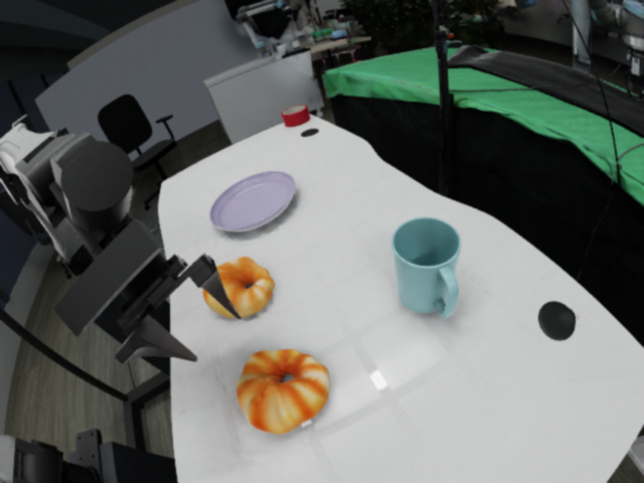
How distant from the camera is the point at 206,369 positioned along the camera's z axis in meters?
0.341

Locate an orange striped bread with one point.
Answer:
(266,387)

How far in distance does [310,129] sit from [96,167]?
0.771 m

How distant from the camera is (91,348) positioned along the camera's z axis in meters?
1.304

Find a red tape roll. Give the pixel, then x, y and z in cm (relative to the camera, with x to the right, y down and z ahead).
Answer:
(289, 116), at (-11.0, -42.2, 88.3)

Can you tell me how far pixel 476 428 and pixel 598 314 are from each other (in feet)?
0.765

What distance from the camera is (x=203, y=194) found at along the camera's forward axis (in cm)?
71.2

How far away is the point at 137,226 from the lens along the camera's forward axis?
5.95 inches

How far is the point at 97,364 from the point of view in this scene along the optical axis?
1.204 meters

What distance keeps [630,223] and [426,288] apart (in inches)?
17.70

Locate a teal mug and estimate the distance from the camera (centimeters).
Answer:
(440, 245), 32.6 centimeters

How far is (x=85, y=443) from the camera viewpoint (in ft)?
0.848

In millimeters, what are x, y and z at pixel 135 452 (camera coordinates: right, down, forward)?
(-307, 347, 298)

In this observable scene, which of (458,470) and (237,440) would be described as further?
(237,440)

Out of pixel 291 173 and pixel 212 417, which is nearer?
pixel 212 417

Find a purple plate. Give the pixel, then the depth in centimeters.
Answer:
(234, 209), 60.5 centimeters

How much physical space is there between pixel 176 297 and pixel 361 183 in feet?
1.382

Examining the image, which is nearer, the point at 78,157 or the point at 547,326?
the point at 78,157

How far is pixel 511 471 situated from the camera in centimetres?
16.7

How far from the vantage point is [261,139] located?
900 millimetres

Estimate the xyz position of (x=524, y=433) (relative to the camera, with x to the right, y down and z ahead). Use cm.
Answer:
(21.1, 19.9, 19.0)
